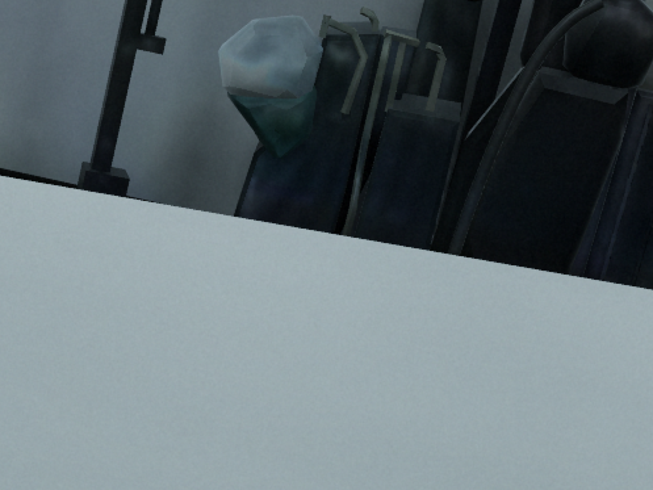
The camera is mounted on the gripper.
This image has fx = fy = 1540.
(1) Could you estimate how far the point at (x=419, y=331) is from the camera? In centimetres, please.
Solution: 57.9
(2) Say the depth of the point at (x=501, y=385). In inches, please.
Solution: 21.0
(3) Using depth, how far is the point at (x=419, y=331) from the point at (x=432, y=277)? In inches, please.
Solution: 3.9
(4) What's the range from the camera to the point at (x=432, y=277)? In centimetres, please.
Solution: 67.6
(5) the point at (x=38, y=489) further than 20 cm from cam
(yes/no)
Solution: Yes.
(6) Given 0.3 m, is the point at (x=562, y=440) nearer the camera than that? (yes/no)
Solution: No.
